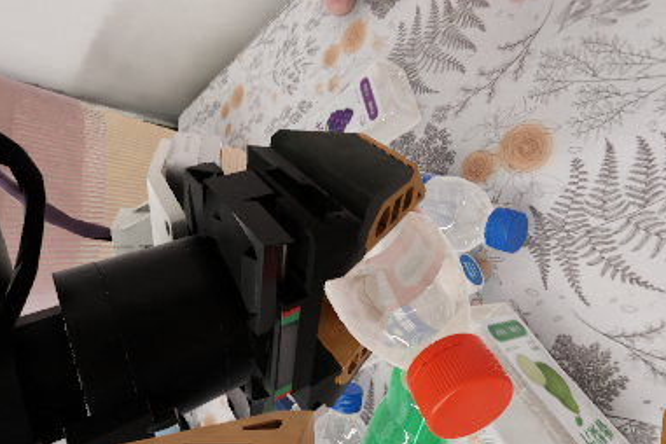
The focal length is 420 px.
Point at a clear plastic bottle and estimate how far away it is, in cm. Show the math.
Location: (388, 308)
Endpoints: (356, 338), (463, 267)
Span in the image = sqrt((463 - 356)^2 + (338 - 267)^2) = 128 px
True span: about 5.0 cm
Depth = focal length * true span / span in the image = 420 * 5.0 / 128 = 16.4 cm
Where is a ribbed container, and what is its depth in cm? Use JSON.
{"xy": [28, 123], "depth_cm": 41.2}
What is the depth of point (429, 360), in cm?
13.3
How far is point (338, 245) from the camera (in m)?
0.128
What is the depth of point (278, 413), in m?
0.066
